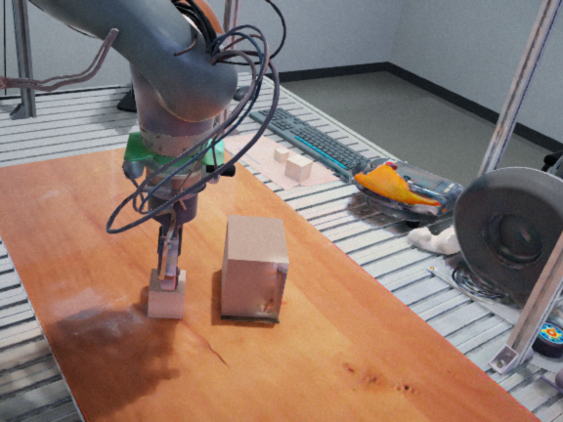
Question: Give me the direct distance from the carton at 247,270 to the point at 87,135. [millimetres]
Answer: 771 mm

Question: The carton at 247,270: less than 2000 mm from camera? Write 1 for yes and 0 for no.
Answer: 1

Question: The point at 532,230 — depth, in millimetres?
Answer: 1074 mm

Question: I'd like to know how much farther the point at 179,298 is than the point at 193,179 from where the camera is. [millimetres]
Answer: 126 mm

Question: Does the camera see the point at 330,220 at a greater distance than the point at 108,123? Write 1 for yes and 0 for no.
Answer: 0

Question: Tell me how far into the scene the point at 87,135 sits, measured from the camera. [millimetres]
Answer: 1442 mm

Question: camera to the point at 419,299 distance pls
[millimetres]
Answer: 1080 mm

